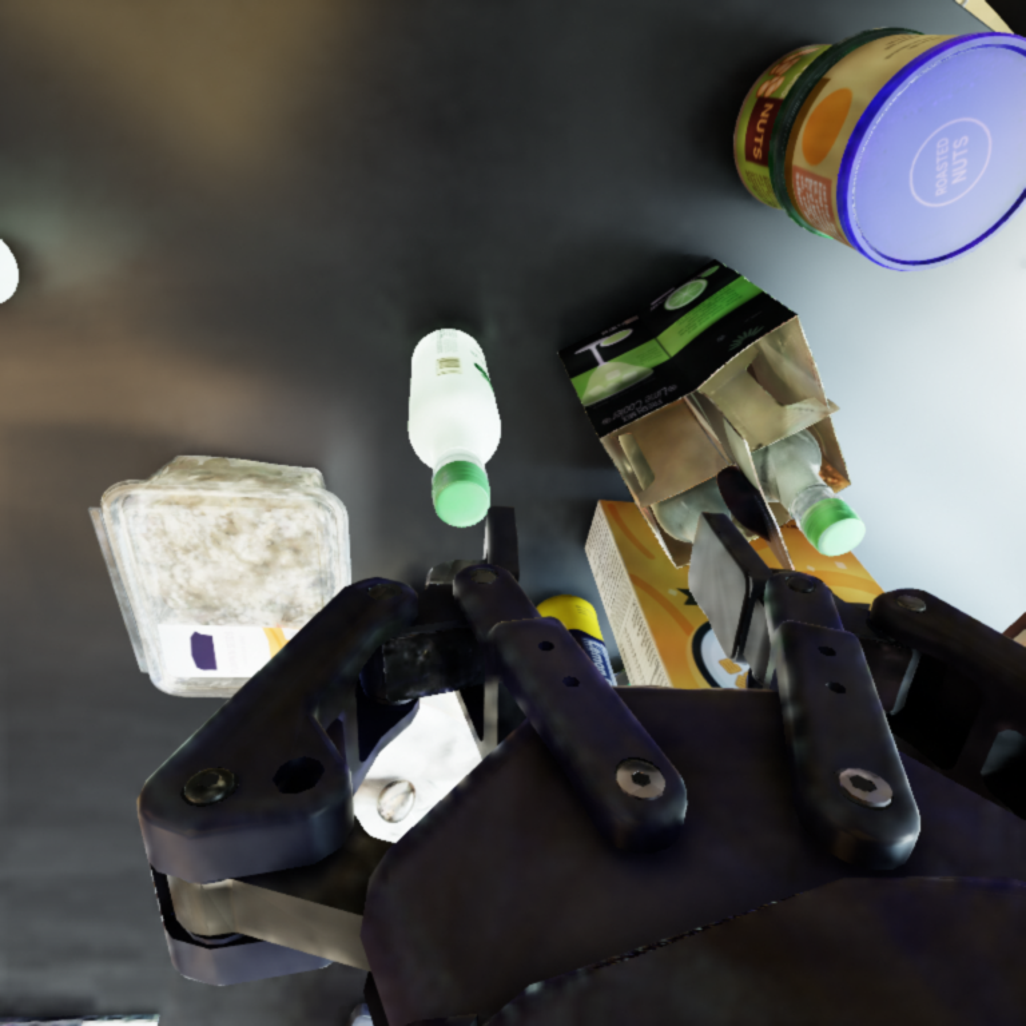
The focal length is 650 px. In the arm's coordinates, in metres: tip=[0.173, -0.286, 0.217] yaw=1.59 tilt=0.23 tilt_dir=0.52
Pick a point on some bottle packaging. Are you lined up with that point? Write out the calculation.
Bottle packaging: at (675, 353)
Where the gripper would land: (500, 275)
Error right in the image ~ 0.091 m
Error up in the image ~ -0.022 m
Image right, in the arm's axes = (cos(yaw), sin(yaw)) = (cos(1.59), sin(1.59)) = (-0.019, 1.000)
Image up, in the arm's axes = (-sin(yaw), cos(yaw)) = (-1.000, -0.019)
Move = error right * image right + error up * image up = 0.091 * (-0.019, 1.000) + (-0.022) * (-1.000, -0.019) = (0.020, 0.091) m
Target = tip + move = (0.173, -0.286) + (0.020, 0.091) = (0.193, -0.195) m
Distance to move = sqrt(0.020**2 + 0.091**2) = 0.093 m
Lined up (within 0.02 m)? 0.093 >= 0.02, so no
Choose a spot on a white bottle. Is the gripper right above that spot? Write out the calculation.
White bottle: at (457, 418)
Where the gripper would land: (500, 275)
Error right in the image ~ -0.032 m
Error up in the image ~ -0.040 m
Image right, in the arm's axes = (cos(yaw), sin(yaw)) = (cos(1.59), sin(1.59)) = (-0.019, 1.000)
Image up, in the arm's axes = (-sin(yaw), cos(yaw)) = (-1.000, -0.019)
Move = error right * image right + error up * image up = -0.032 * (-0.019, 1.000) + (-0.040) * (-1.000, -0.019) = (0.041, -0.031) m
Target = tip + move = (0.173, -0.286) + (0.041, -0.031) = (0.214, -0.317) m
Distance to move = sqrt(0.041**2 + (-0.031)**2) = 0.051 m
Lined up (within 0.02 m)? 0.051 >= 0.02, so no
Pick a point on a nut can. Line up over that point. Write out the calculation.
Nut can: at (871, 143)
Where the gripper would land: (500, 275)
Error right in the image ~ 0.133 m
Error up in the image ~ 0.086 m
Image right, in the arm's axes = (cos(yaw), sin(yaw)) = (cos(1.59), sin(1.59)) = (-0.019, 1.000)
Image up, in the arm's axes = (-sin(yaw), cos(yaw)) = (-1.000, -0.019)
Move = error right * image right + error up * image up = 0.133 * (-0.019, 1.000) + 0.086 * (-1.000, -0.019) = (-0.089, 0.131) m
Target = tip + move = (0.173, -0.286) + (-0.089, 0.131) = (0.084, -0.155) m
Distance to move = sqrt((-0.089)**2 + 0.131**2) = 0.158 m
Lined up before moving (within 0.02 m)? 0.158 >= 0.02, so no
